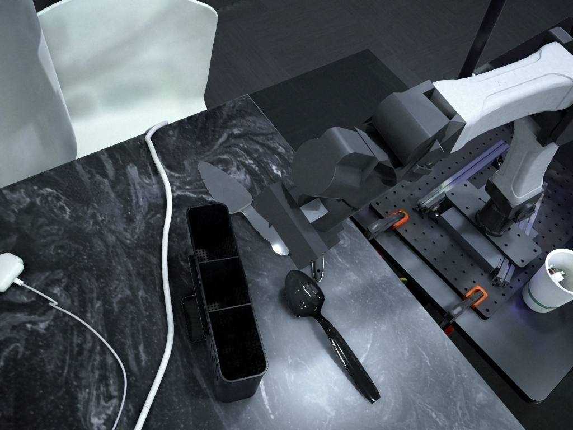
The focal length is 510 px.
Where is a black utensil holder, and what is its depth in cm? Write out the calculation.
Pixel: (223, 333)
Opposite edges: (191, 206), (240, 399)
Span in the image = sqrt((240 - 191)^2 + (399 - 206)^2) = 199 px
Real span: about 27.9 cm
Distance = focal length * real span / span in the image = 510 * 27.9 / 199 = 71.5 cm
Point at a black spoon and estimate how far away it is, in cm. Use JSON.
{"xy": [296, 283], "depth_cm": 79.3}
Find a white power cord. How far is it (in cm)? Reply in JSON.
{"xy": [169, 198], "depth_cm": 84.4}
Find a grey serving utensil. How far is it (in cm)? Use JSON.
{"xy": [224, 194], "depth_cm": 88.9}
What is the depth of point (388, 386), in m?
0.744
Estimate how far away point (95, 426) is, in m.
0.665
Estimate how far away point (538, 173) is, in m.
0.790
